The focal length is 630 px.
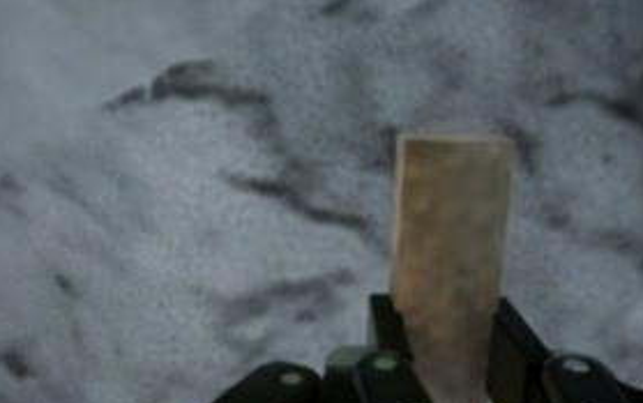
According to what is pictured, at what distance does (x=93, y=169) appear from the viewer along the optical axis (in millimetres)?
224

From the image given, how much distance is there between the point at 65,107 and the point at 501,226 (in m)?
0.153

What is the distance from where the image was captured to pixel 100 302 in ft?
0.777

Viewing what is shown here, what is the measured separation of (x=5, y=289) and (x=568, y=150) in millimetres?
213

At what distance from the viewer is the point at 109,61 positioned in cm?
21.4

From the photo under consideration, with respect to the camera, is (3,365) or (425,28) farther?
(3,365)

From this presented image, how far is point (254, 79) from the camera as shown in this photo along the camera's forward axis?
0.710 feet

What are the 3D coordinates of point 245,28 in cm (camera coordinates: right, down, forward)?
(-2.6, -5.8, 21.2)

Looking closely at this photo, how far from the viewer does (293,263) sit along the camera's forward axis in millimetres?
234

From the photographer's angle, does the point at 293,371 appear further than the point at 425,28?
No

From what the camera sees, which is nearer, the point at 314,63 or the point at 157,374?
the point at 314,63

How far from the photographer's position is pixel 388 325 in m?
0.145

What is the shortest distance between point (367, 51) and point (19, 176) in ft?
0.427

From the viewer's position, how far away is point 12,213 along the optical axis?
0.745 feet

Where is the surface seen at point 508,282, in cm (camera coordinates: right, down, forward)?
(7.1, 3.1, 23.8)

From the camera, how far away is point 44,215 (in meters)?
0.228

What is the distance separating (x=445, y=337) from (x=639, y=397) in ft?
0.149
